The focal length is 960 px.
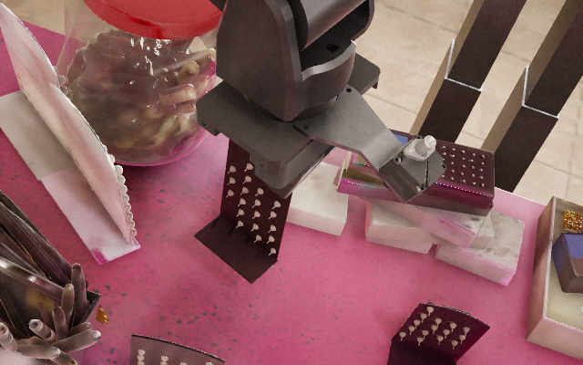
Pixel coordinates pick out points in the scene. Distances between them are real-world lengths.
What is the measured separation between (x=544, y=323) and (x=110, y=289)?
337mm

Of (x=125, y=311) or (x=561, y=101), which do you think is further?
(x=561, y=101)

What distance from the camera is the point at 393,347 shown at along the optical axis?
2.430 feet

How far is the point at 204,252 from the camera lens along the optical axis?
76.0 cm

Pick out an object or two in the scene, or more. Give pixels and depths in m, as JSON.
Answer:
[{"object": "whitish case", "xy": [453, 226], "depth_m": 0.761}, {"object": "white case", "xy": [378, 223], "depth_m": 0.769}, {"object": "black earring display stand", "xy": [424, 335], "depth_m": 0.721}, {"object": "white pearl stud card", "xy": [90, 213], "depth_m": 0.756}]

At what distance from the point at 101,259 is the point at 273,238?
0.135m

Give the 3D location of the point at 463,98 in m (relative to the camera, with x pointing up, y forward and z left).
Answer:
(0.098, 1.120, -0.199)

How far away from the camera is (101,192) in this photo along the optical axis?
0.734 metres

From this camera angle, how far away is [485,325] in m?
0.682

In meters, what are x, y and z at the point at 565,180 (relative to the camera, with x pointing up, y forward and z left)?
(0.006, 2.430, -0.690)

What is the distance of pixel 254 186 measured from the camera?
674mm

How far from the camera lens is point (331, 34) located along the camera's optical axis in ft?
1.753

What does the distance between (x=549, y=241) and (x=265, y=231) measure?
26.0cm

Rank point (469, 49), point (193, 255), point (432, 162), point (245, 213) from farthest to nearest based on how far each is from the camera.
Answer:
point (469, 49) > point (193, 255) > point (245, 213) > point (432, 162)

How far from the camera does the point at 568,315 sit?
2.554 feet

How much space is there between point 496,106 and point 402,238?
1.843 m

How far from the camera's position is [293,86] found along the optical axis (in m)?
0.510

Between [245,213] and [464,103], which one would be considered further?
[464,103]
